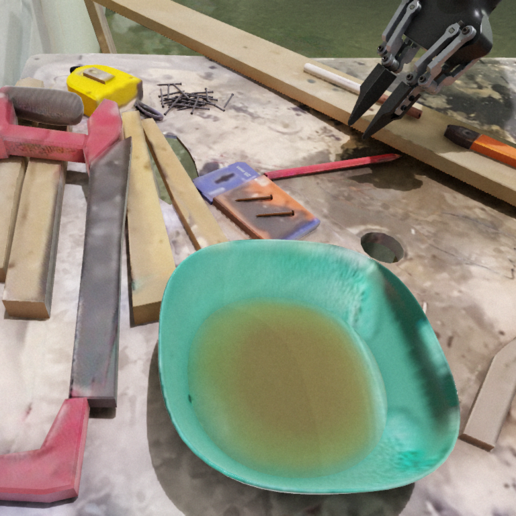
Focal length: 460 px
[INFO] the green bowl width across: 7 inches
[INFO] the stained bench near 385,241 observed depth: 17 inches
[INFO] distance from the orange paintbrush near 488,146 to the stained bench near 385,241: 6 inches
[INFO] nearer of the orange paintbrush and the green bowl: The green bowl
